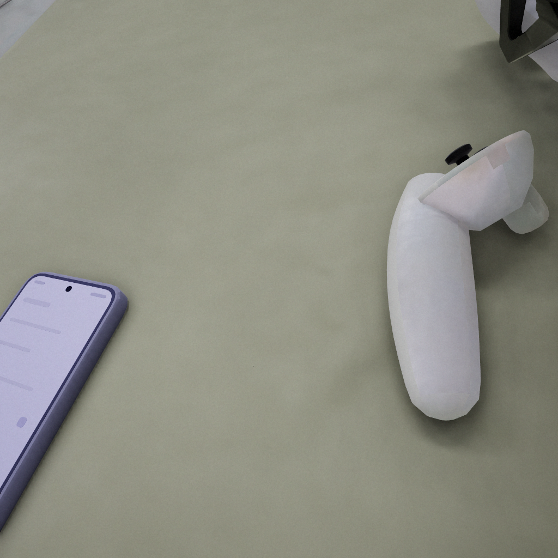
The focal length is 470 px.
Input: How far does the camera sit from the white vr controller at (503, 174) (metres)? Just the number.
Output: 0.186
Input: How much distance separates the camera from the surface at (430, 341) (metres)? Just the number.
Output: 0.176
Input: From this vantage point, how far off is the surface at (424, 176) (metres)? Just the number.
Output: 0.216
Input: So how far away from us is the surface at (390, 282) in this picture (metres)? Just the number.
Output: 0.201
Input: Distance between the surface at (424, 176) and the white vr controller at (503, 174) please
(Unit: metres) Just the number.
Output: 0.037
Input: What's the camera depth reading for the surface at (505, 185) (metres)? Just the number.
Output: 0.188
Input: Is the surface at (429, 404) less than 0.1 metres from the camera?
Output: Nope
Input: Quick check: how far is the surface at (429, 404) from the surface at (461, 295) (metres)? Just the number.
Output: 0.044
